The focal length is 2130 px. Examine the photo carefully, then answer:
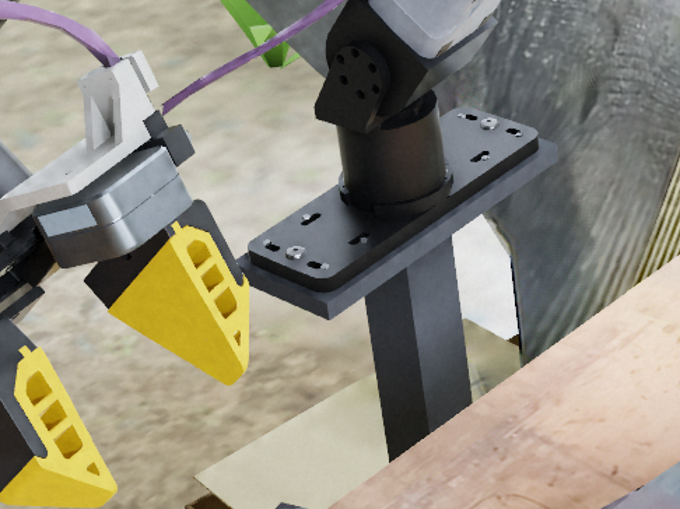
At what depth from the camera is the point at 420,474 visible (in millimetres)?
1101

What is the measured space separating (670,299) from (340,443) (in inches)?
35.58

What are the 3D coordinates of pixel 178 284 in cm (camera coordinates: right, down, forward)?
(-6.3, 1.2, 83.2)

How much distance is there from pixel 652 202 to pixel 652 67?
111 millimetres

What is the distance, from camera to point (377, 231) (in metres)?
1.258

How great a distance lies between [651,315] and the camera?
3.912ft

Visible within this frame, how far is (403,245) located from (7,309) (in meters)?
0.472

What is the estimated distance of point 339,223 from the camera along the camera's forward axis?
127.1 centimetres

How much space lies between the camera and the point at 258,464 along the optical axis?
81.17 inches

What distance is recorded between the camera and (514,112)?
1.773m

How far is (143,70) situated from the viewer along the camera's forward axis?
76.3cm

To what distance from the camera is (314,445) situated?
207.6cm

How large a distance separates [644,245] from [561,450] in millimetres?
679

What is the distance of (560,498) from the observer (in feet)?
3.512

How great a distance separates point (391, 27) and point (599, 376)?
225mm

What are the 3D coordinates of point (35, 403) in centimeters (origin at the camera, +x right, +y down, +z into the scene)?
(-11.0, 5.4, 77.8)

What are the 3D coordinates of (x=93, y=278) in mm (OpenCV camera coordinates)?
(-100, 10, 862)
